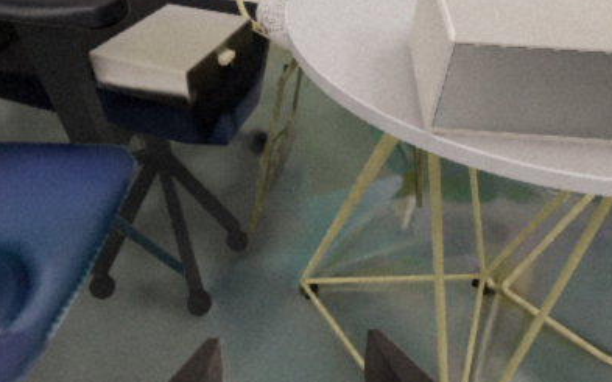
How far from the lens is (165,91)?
73.1cm

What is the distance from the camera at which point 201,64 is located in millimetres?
739

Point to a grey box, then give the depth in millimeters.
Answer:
(175, 56), 738 millimeters

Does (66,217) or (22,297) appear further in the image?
(66,217)

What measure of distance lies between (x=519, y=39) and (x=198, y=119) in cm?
55.5

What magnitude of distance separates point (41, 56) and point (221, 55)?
11.31 inches

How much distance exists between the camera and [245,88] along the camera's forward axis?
0.803 meters

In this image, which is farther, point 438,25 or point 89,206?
point 89,206

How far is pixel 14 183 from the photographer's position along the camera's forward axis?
25.17 inches

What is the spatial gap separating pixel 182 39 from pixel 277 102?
21.3 cm

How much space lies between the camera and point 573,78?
28.5cm

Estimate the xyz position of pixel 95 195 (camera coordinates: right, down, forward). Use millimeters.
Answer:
(-300, 7, 628)

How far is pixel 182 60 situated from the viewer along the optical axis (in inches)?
28.80

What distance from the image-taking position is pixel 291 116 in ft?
4.722

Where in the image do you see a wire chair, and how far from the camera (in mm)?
(260, 176), 980 mm

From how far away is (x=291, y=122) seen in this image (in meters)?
1.423

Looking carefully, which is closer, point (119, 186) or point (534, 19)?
point (534, 19)

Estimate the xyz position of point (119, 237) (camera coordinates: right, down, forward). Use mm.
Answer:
(-401, 100, 942)

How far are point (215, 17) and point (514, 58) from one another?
2.274 feet
